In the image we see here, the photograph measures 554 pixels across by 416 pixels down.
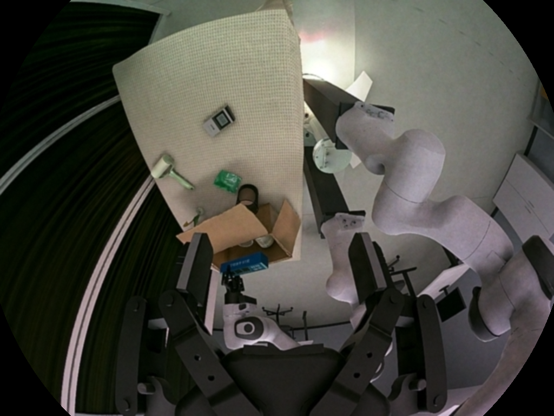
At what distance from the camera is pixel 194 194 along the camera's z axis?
806 mm

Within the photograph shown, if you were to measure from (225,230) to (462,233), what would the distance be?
0.692 metres

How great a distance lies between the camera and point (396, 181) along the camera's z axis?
1.111 ft

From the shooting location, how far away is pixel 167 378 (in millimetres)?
752

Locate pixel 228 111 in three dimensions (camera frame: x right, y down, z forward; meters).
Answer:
(-0.151, -0.297, 0.563)

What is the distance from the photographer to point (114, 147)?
0.780 meters

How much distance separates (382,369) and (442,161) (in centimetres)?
53.2

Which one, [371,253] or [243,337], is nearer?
[371,253]

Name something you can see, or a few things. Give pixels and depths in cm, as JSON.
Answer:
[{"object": "green lint roller", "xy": [165, 164], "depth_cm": 65.1}, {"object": "green packet", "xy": [222, 182], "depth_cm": 76.0}]

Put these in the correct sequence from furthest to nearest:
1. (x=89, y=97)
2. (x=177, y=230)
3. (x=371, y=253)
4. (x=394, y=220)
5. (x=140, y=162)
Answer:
1. (x=177, y=230)
2. (x=140, y=162)
3. (x=89, y=97)
4. (x=394, y=220)
5. (x=371, y=253)

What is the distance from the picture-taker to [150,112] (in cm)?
54.8

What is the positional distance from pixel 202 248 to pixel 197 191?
0.759m

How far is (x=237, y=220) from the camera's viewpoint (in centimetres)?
67.8

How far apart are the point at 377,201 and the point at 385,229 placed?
0.067m

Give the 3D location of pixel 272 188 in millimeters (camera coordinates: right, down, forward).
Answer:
(-18, -77, 805)

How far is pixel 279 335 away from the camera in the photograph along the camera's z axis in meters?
0.654

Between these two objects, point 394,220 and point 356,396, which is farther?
point 394,220

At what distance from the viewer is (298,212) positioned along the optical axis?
0.899 meters
